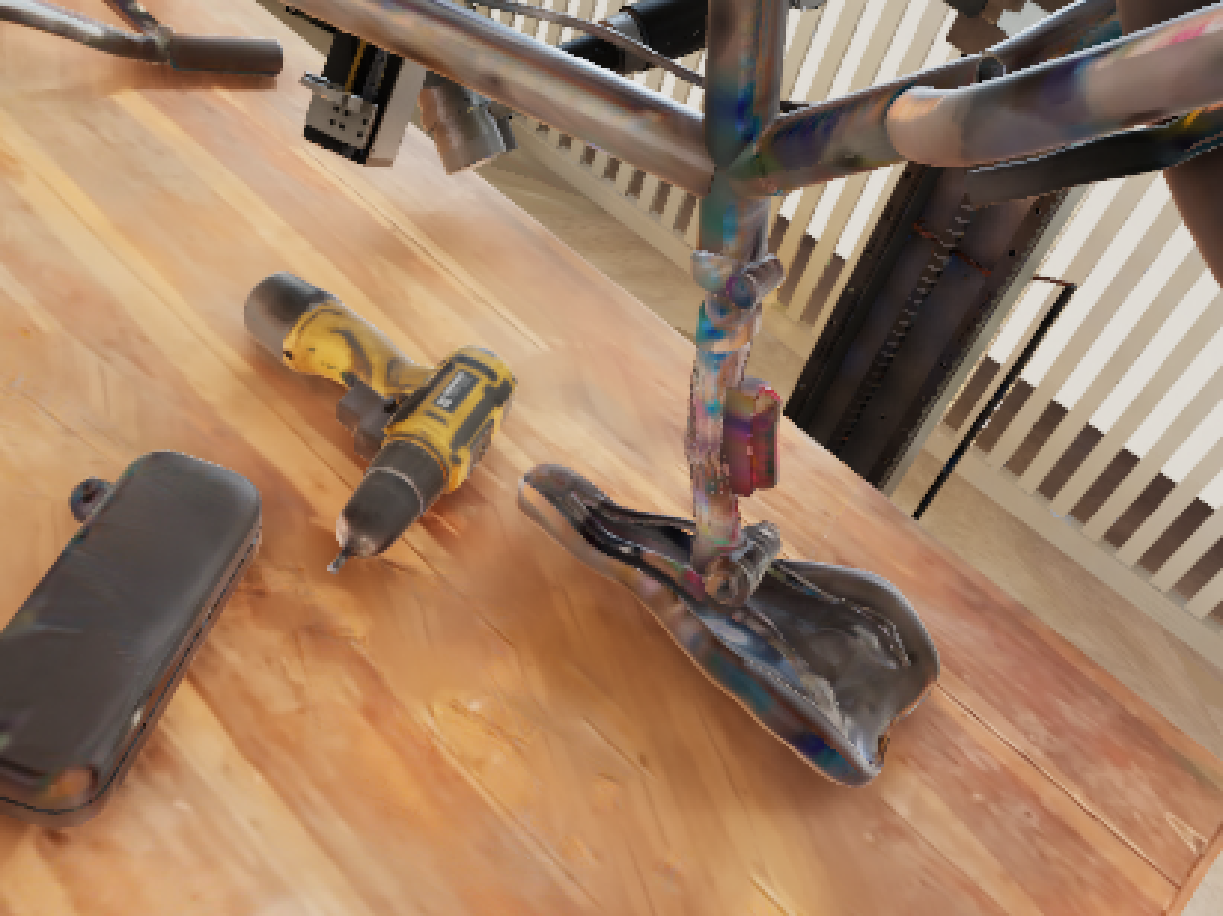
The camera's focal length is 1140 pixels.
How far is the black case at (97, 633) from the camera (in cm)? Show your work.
Physical size ~ 8.5 cm
Edge pixels: (29, 593), (181, 682)
Size in pixels = sqrt((181 - 29)**2 + (682 - 593)**2) = 176 px
Depth = focal length * physical size / size in pixels = 1140 * 8.5 / 176 = 55.1 cm
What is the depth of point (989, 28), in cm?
87.8
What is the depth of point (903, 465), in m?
1.154
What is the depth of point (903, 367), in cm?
112.7
